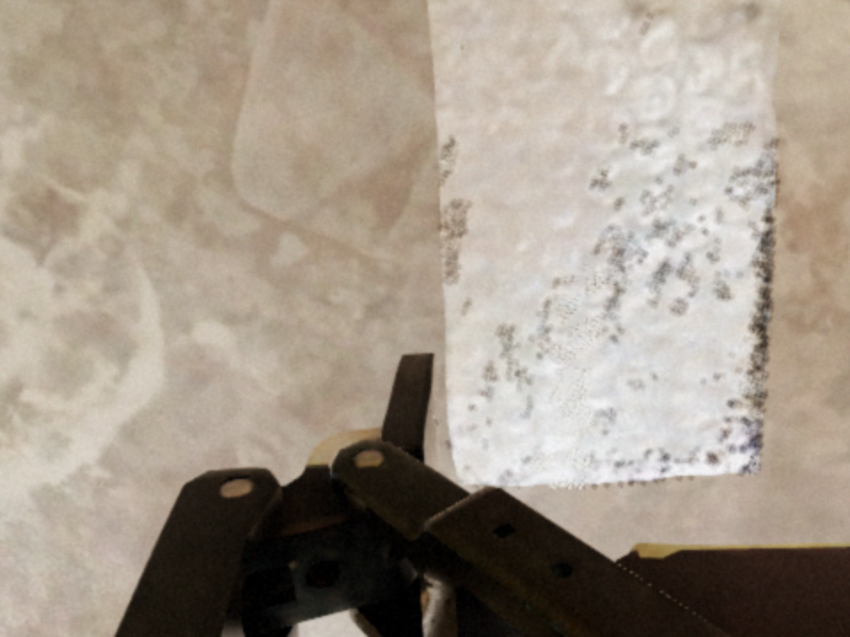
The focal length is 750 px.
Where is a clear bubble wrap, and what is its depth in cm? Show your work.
Location: (666, 293)
Endpoints: (436, 227), (787, 213)
Span in the image = √((787 − 436)² + (227 − 213)²) = 351 px
Actual span ≈ 8.1 cm
Depth = focal length × actual span ÷ span in the image = 750 × 8.1 ÷ 351 = 17.3 cm
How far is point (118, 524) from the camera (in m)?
0.217
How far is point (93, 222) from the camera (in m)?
0.191
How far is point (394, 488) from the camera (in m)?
0.102
